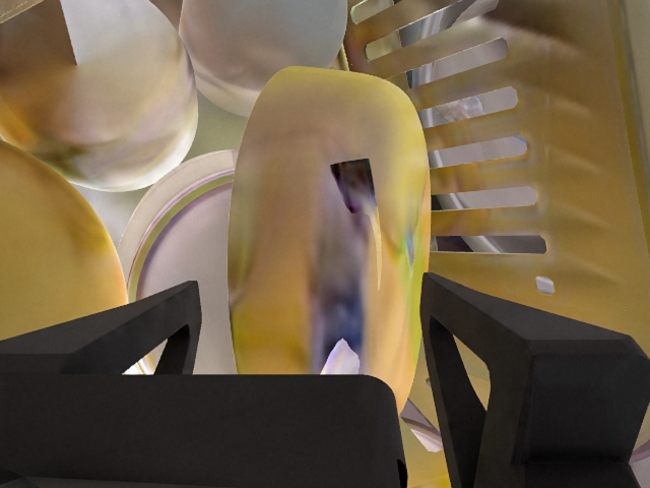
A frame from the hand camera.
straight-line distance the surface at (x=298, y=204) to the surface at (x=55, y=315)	7.9 centimeters
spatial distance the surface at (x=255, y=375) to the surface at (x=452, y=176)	19.4 centimeters
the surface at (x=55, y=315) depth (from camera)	16.4 centimeters
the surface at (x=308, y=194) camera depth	16.0 centimeters
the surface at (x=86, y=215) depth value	17.6 centimeters
